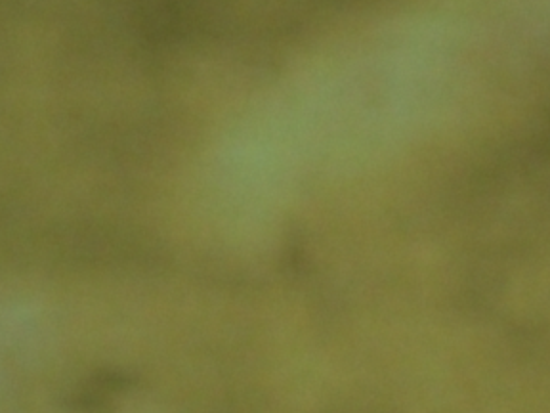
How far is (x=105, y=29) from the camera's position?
0.05m

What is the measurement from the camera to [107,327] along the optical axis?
0.204 ft

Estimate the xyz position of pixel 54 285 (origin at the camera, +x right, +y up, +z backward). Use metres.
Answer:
(-0.010, -0.004, -0.061)

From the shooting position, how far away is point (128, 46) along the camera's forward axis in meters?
0.05

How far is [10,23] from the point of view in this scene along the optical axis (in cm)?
5.5

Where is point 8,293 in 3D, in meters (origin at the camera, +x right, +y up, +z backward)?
(-0.012, -0.004, -0.062)

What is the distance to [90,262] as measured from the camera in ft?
0.20

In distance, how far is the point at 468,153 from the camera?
55 millimetres

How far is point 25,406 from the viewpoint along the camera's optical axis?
2.58 inches

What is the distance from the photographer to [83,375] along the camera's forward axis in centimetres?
6.4

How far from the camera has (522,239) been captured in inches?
2.24

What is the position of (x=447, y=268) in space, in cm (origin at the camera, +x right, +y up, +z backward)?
(0.8, -0.3, -5.8)
